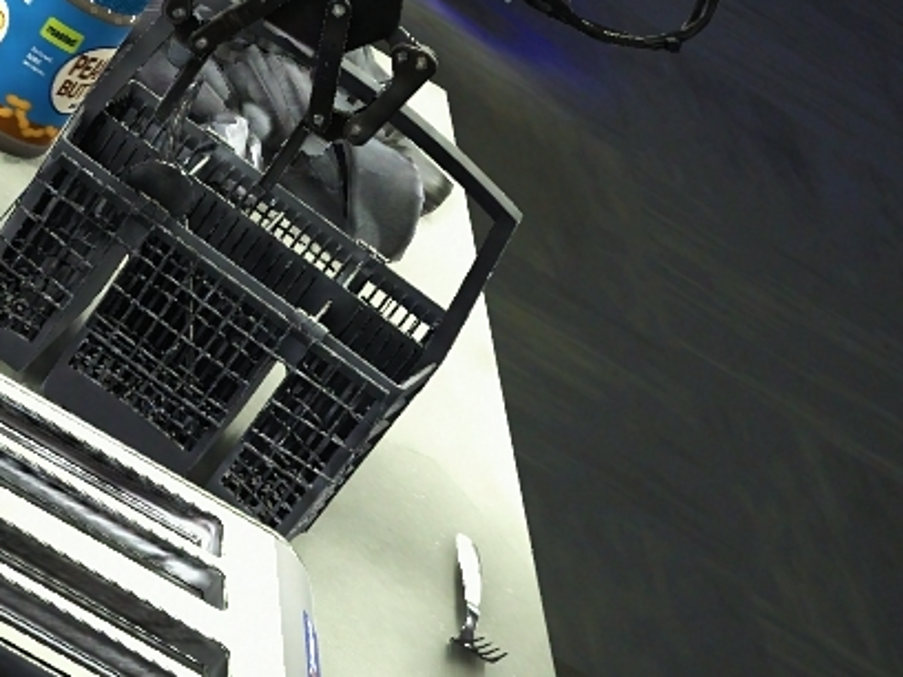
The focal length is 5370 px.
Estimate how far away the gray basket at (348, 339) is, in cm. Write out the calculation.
Real size ≈ 23.3 cm
Opposite edges: (62, 133), (422, 388)
Size in pixels = √((422 - 62)² + (388 - 133)²) = 441 px
Depth = focal length · real size / size in pixels = 5370 · 23.3 / 441 = 283.7 cm
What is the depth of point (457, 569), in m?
2.893
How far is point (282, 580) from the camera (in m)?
2.232
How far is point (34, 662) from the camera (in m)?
2.032
